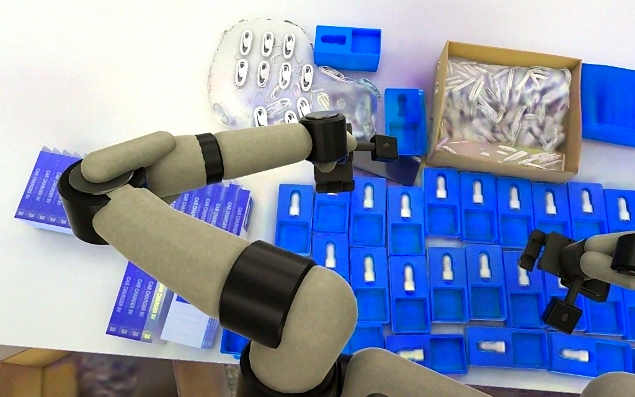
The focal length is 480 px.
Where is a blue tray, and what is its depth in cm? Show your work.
Location: (528, 352)
Endpoints: (466, 345), (547, 349)
Apparent size = sqrt((547 - 466)^2 + (349 - 345)^2) = 81 px
Real size: about 16.9 cm
Depth = focal length * real size / apparent size = 480 * 16.9 / 81 = 100.1 cm
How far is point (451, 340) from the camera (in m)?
1.02
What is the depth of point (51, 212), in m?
1.04
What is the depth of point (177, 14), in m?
1.29
